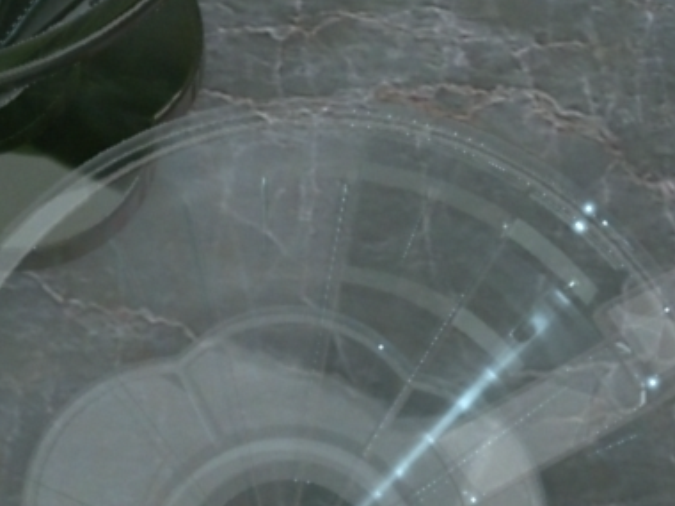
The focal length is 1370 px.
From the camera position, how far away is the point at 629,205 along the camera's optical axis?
11.22 inches

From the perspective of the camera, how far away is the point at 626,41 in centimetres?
30.1

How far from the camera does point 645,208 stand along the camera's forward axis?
28.5 cm

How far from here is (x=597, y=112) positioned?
0.960ft

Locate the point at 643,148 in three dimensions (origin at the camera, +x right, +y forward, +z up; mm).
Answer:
(65, 291, 22)

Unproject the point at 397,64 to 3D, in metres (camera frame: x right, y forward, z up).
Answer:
(0.013, 0.291, 0.040)

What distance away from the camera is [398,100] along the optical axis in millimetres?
287

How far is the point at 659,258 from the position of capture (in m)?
0.281

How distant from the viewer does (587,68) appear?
11.68 inches

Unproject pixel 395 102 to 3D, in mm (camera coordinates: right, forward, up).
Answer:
(12, 287, 31)

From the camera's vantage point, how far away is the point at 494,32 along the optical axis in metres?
0.297

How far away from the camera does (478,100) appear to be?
11.42 inches
